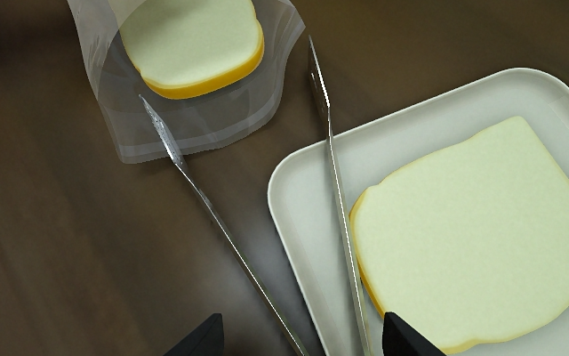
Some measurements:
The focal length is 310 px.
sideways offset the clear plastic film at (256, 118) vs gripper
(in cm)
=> 3.4 cm left
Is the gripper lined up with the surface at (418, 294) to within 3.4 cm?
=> no
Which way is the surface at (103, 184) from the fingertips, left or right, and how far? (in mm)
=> 143 mm left
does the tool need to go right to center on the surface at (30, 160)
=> no
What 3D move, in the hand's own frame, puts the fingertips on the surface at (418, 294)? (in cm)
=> 6.4 cm right, 3.1 cm down, 6.0 cm forward
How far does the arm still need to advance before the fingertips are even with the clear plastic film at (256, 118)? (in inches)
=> 5.5 in
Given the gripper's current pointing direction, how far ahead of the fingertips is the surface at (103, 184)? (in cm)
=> 11.6 cm
